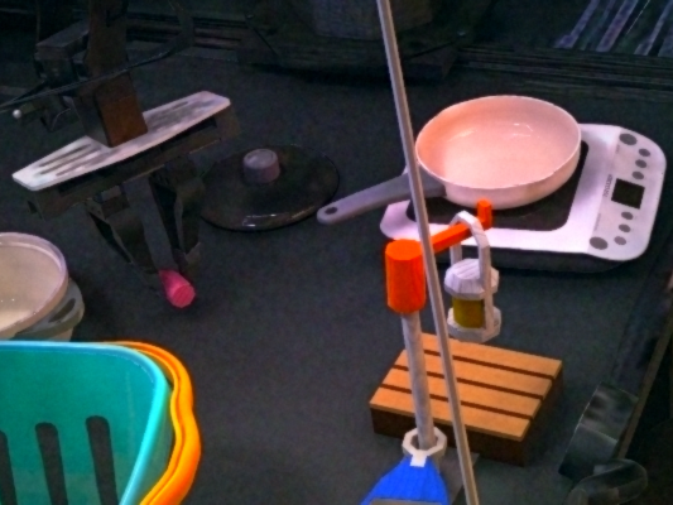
**If I drew a straight line from the teal basket at (139,412) to the point at (351,80), how long would it be in mm? Just the number.**
520

**The lantern at (467,320) and the bung at (181,293): which one is nearer to the camera?**
lantern

**Distance of the point at (546,283) relative to the bung at (181,293) in mm? Just the number.**
250

**How far is the teal basket at (139,412) from where the picture was taken in mm? Just the number.**
970

**Give the 3D distance separating the lantern at (467,320) and the toy frying pan at (515,153). Measure in mm. Just the number.**
284

**Which of the two, the toy frying pan at (515,153) or the point at (486,431), is further from the camera?**
toy frying pan at (515,153)

**Please tell me the depth of the point at (346,437) as seen from the camera. Measure in mm. Just the number.**
1069

**Camera-to-point at (546,283) range in mm? Just the number.**
1166

